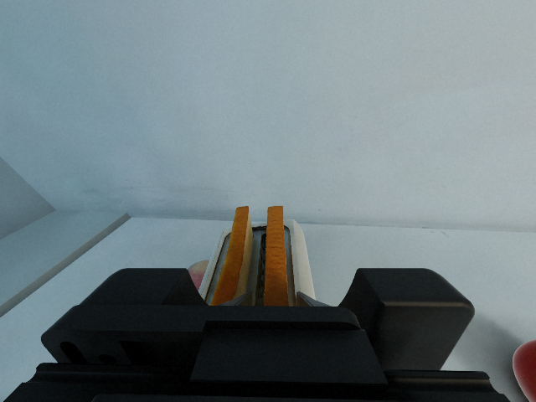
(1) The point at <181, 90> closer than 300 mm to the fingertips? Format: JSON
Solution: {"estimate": false}
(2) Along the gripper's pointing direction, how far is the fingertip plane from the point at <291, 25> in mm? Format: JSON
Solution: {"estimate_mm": 259}
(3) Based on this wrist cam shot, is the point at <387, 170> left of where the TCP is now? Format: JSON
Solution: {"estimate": false}
